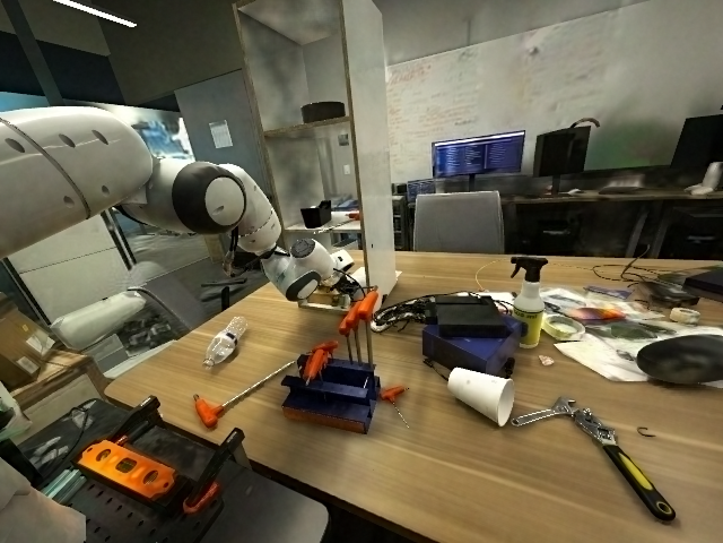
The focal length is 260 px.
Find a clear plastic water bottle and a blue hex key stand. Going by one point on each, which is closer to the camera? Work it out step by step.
Clear plastic water bottle: at (212, 354), depth: about 73.9 cm
Blue hex key stand: at (347, 411), depth: about 54.4 cm
Compare the depths: 54.4 < 73.9
Answer: blue hex key stand
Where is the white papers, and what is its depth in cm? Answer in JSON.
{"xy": [598, 354], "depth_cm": 65.8}
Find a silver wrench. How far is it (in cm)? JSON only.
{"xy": [528, 419], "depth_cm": 52.1}
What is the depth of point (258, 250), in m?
0.572
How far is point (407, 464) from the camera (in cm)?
47.2
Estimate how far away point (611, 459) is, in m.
0.442
